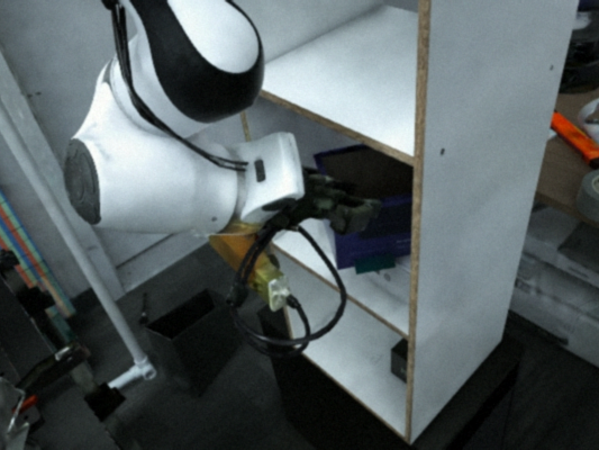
How much distance separates the camera from the black open-top container at x=212, y=340? Use metres. around 1.6 meters
Is it the case that point x=266, y=233 lies farther from the camera than point x=528, y=447? no
Let me know the depth of the filament spool at x=584, y=79. Use metres. around 1.3 meters
Given point x=229, y=137 and point x=6, y=191, return the one closer to the camera. point x=6, y=191
What is the depth value of point x=134, y=155? Use metres. around 0.4 meters
What is the distance between the camera and point x=115, y=134? Use metres. around 0.4 meters
